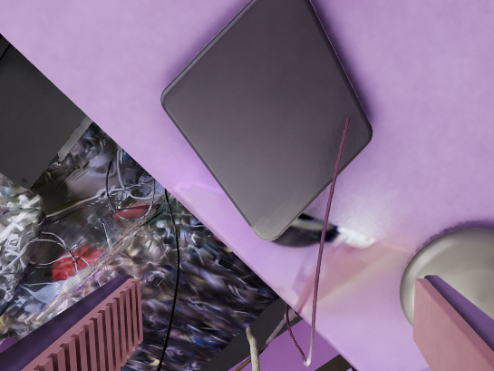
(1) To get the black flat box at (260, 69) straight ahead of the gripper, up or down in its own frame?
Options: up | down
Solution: up
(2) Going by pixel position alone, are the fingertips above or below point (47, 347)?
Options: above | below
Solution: above
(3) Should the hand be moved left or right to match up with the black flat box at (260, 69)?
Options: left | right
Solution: left
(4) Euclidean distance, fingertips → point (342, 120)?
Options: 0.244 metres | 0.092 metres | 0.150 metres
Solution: 0.092 metres
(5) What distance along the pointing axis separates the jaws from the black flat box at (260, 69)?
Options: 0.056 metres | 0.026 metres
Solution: 0.056 metres
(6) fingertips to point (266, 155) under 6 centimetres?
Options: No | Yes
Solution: No
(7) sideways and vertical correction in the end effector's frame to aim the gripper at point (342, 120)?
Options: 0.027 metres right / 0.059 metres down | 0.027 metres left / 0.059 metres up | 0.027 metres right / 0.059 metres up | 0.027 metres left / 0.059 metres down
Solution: 0.027 metres right / 0.059 metres up
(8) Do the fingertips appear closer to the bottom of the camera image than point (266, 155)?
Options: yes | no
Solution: yes
